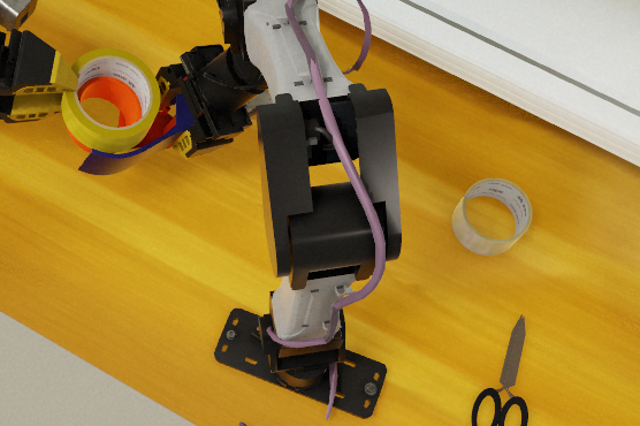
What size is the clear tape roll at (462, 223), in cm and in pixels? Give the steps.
Real span ≈ 9.6 cm
Opposite edges: (462, 245), (520, 187)
Span in the image = √((520 − 462)² + (245 − 187)²) = 82 px
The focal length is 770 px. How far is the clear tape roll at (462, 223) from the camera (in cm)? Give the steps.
Distance from the camera = focal length × real span / span in the image = 770 × 9.6 / 82 = 90.1 cm
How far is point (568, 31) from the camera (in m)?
0.878
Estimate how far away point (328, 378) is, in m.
0.904
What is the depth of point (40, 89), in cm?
76.7
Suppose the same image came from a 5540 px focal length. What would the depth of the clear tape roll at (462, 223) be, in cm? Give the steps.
Distance from the camera = focal length × real span / span in the image = 5540 × 9.6 / 82 = 648.6 cm
